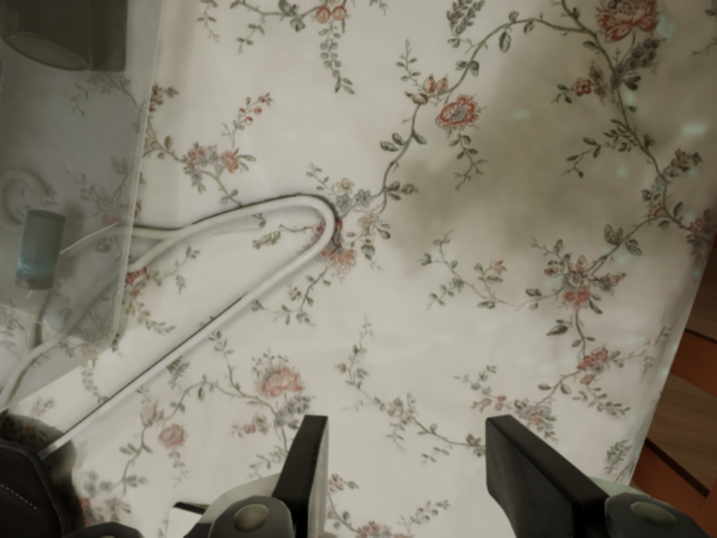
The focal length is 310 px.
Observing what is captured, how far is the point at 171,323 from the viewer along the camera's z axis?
257 millimetres

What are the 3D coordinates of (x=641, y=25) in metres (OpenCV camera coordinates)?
(0.168, -0.144, 0.186)

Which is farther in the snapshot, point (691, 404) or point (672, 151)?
point (691, 404)

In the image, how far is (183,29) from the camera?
0.218 meters

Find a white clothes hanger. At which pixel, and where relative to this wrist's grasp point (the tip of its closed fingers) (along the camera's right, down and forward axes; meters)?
(219, 218), offset (-0.118, -0.090, 0.142)

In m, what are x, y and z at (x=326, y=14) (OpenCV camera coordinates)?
(-0.021, -0.168, 0.207)

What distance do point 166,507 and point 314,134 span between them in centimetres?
33.6

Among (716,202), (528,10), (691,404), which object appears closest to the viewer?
(528,10)

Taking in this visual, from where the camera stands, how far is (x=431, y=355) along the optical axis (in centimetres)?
22.8

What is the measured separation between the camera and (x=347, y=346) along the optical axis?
0.240 meters

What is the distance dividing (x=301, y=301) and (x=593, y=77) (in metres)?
0.237

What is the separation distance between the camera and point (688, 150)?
0.199m

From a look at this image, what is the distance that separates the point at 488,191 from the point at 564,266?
0.074 metres

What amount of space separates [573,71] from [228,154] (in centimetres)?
22.7

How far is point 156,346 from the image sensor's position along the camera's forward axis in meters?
0.265

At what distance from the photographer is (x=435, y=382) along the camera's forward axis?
230mm

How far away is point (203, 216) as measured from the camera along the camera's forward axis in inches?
9.70

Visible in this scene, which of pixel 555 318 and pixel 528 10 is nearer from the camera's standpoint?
pixel 528 10
